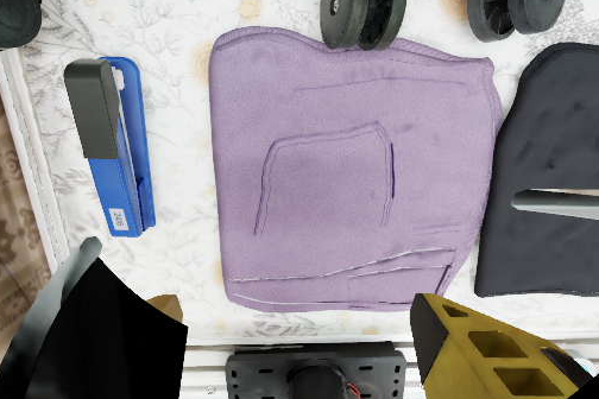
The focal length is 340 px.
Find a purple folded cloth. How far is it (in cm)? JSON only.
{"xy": [385, 153], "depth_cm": 31.4}
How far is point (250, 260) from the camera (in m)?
0.35
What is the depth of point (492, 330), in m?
0.09
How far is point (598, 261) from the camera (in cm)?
34.3
